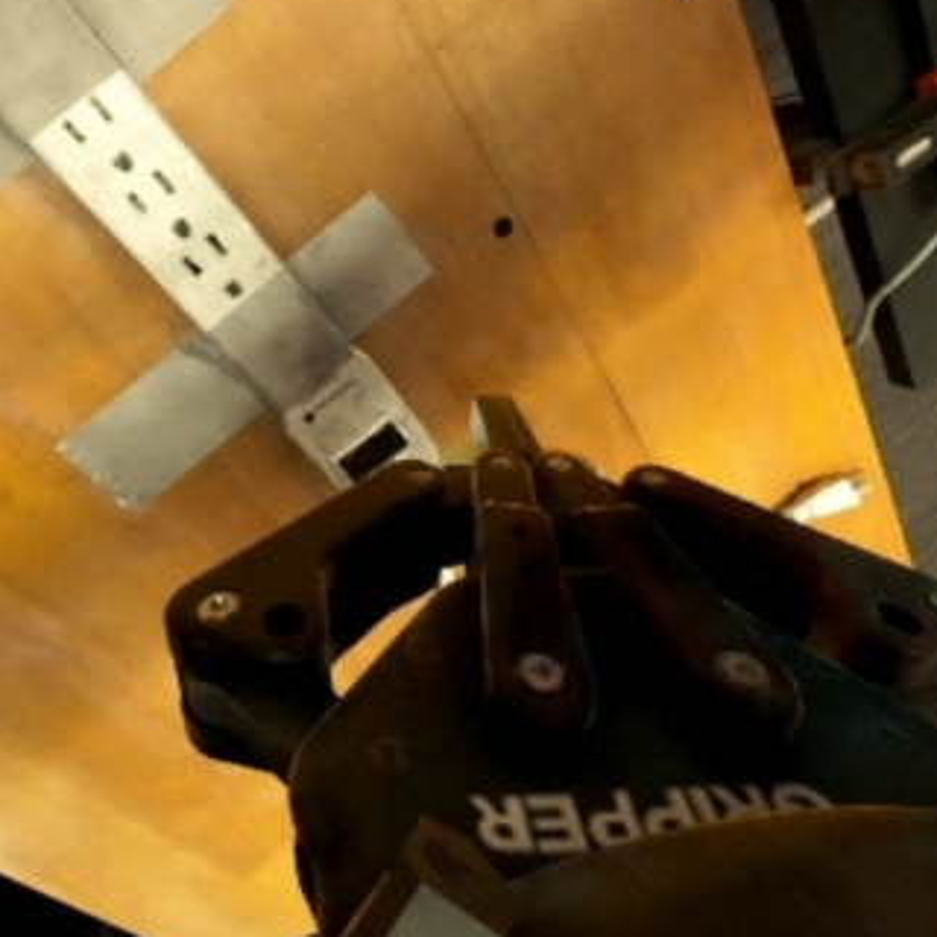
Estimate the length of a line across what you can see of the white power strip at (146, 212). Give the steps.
Physical size ≈ 4.1 cm
Edge pixels: (117, 237), (201, 166)
Apparent size = √((201 − 117)² + (237 − 166)²) = 110 px
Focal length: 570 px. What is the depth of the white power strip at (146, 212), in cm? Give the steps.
Distance from the camera = focal length × physical size / apparent size = 570 × 4.1 / 110 = 21.2 cm
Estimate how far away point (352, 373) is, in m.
0.255
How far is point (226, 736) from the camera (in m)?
0.083
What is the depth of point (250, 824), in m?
0.367
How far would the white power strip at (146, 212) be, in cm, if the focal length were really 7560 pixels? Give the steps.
Distance from the camera = focal length × physical size / apparent size = 7560 × 4.1 / 110 = 281.8 cm
